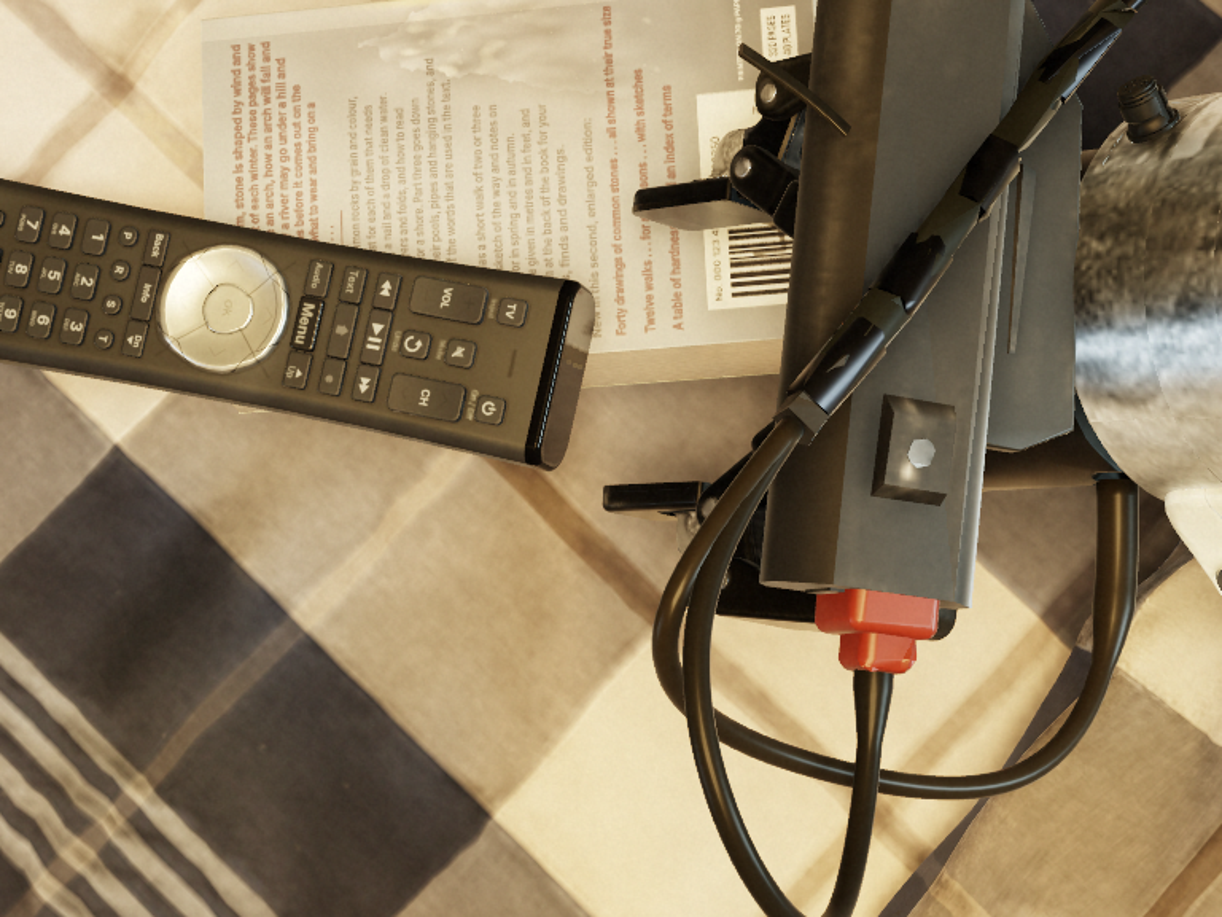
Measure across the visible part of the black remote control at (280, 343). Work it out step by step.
Physical size ≈ 4.7 cm
Endpoints: (269, 410), (300, 237)
Apparent size = √((300 − 269)² + (410 − 237)²) = 176 px
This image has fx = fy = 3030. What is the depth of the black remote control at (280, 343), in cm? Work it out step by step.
Distance from the camera = focal length × physical size ÷ apparent size = 3030 × 4.7 ÷ 176 = 80.9 cm
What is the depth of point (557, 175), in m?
0.826
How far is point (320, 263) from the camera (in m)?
0.811
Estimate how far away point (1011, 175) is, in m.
0.594
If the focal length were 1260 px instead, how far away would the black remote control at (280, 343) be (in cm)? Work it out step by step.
Distance from the camera = focal length × physical size ÷ apparent size = 1260 × 4.7 ÷ 176 = 33.6 cm
